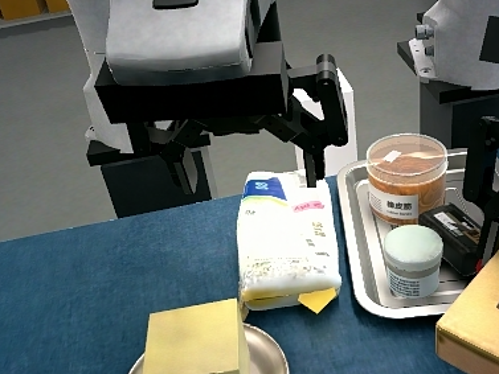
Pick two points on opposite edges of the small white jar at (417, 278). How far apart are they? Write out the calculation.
Real size ≈ 4.6 cm
Endpoints: (388, 278), (439, 279)
Apparent size = √((439 - 388)² + (279 - 278)²) = 51 px
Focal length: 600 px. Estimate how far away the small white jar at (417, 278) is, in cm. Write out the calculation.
Depth = focal length × real size / apparent size = 600 × 4.6 / 51 = 54.1 cm
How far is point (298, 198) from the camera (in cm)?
63.5
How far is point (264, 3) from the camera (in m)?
0.30
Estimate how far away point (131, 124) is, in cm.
39.9
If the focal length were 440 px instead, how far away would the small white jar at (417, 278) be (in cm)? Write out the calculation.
Depth = focal length × real size / apparent size = 440 × 4.6 / 51 = 39.7 cm
